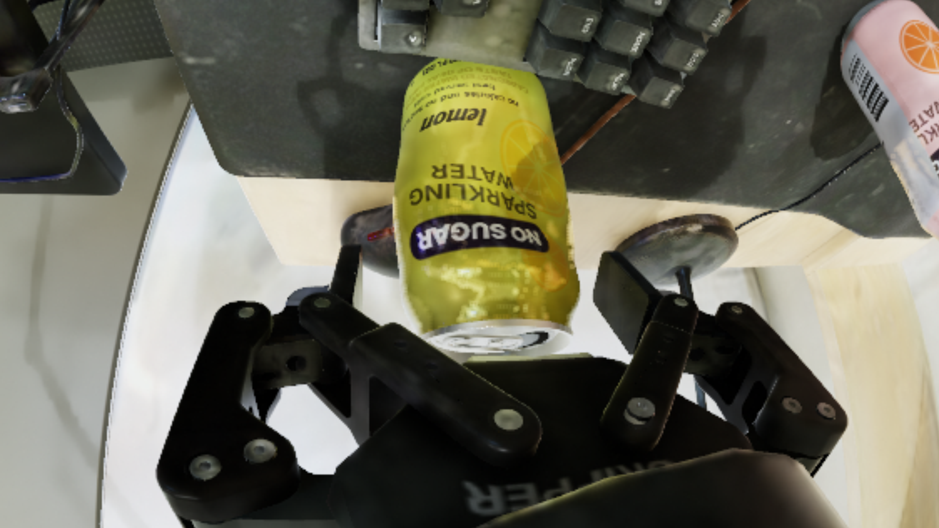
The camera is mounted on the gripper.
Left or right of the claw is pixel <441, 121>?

left

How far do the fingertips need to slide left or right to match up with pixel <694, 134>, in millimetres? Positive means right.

+140

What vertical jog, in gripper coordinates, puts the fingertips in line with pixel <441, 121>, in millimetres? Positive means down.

-50

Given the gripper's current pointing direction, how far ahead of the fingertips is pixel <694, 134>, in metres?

0.071

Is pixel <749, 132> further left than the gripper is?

no

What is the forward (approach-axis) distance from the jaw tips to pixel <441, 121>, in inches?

0.3

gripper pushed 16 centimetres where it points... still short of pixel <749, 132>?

no

